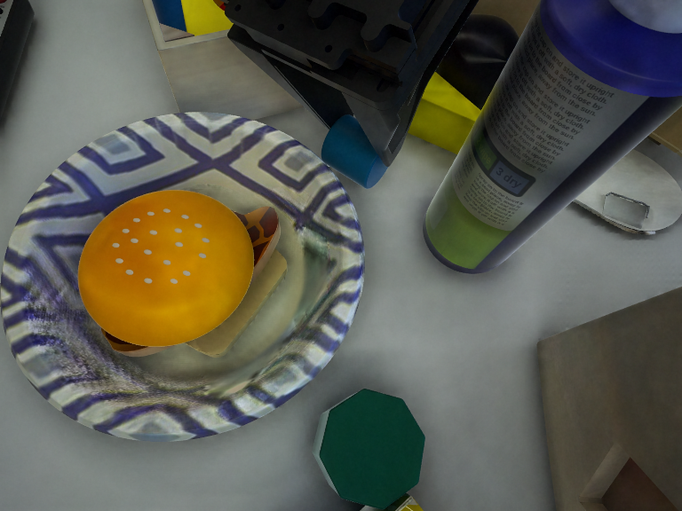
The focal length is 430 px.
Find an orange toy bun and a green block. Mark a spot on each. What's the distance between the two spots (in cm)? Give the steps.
Orange toy bun: at (152, 266), depth ≈ 17.1 cm
Green block: at (357, 464), depth ≈ 15.3 cm
Offset across the image ≈ 10.8 cm
Depth offset = 17.1 - 15.3 = 1.8 cm
Straight-line distance = sqrt(offset across the image^2 + depth offset^2) = sqrt(10.8^2 + 1.8^2) = 10.9 cm
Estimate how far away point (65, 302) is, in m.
0.18
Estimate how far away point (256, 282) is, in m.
0.21
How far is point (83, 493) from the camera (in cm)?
17.7
